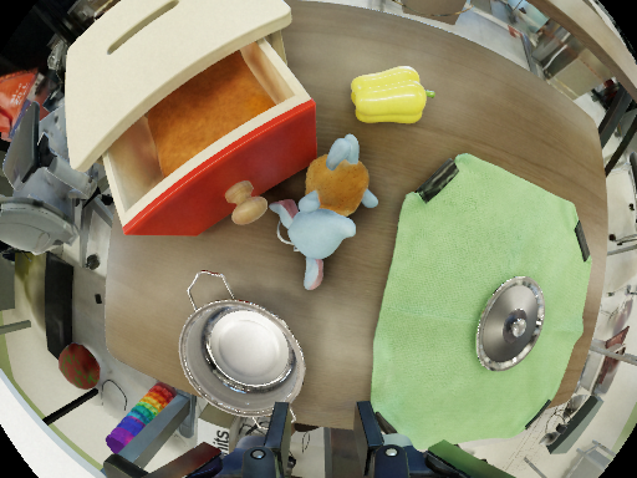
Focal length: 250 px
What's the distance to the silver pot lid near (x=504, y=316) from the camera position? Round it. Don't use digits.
Eighteen centimetres.
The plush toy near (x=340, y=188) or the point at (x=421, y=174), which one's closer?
The plush toy near (x=340, y=188).
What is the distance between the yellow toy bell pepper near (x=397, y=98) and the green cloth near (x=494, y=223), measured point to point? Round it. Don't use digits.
Fourteen centimetres.
